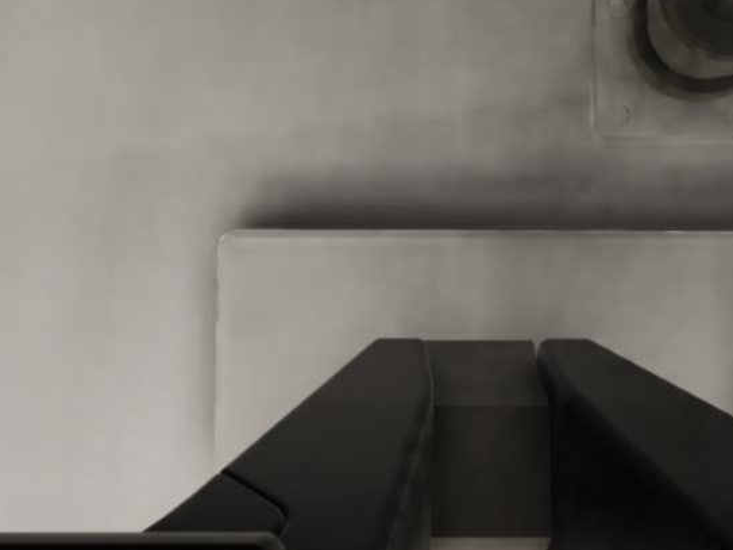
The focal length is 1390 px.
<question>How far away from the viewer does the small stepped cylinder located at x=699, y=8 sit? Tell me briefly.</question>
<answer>It's roughly 5.2 in from the lens.</answer>
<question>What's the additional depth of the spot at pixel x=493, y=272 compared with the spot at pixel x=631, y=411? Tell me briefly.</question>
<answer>The spot at pixel x=493, y=272 is farther by 2.3 in.</answer>
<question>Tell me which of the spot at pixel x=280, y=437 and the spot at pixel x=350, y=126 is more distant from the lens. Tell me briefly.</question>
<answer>The spot at pixel x=350, y=126 sits farther back.</answer>
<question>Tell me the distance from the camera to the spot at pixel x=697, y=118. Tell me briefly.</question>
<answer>The camera is 6.1 in from the spot at pixel x=697, y=118.</answer>
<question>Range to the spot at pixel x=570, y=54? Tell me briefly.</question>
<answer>Roughly 6.2 in from the viewpoint.</answer>
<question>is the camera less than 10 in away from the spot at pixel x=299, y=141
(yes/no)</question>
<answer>yes</answer>
